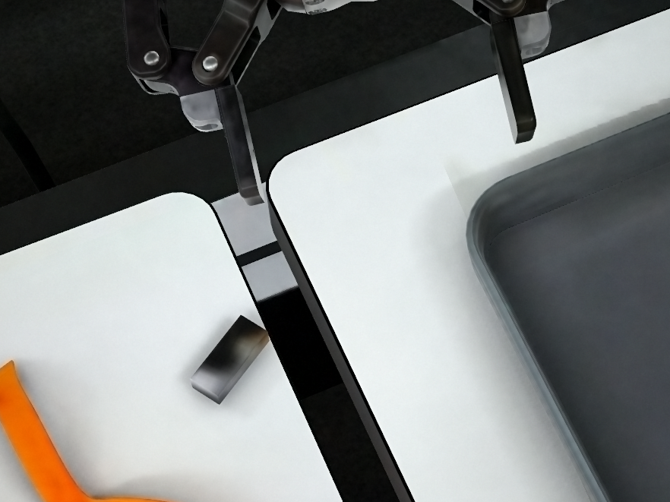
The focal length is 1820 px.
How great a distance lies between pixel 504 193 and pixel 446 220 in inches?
1.18

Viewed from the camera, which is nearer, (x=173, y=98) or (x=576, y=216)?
(x=576, y=216)

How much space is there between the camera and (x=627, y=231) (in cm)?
69.9

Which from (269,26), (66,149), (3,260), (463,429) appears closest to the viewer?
(269,26)

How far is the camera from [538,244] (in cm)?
69.7

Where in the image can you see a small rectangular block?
(230,363)

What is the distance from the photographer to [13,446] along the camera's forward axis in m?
0.679

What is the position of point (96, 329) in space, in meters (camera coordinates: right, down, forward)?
(-0.092, 0.030, 0.701)

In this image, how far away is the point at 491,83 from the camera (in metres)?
0.737

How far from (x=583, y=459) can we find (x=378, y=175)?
15.2 cm

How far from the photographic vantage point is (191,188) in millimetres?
910

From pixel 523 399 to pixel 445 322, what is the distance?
43 millimetres

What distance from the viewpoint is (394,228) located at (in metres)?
0.707

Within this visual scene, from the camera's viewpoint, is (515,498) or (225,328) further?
(225,328)

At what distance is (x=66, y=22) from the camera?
1692 mm

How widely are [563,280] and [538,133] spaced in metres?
0.068

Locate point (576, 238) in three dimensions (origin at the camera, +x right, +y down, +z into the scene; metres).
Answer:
(0.093, -0.005, 0.698)

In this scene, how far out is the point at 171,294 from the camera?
0.707 meters
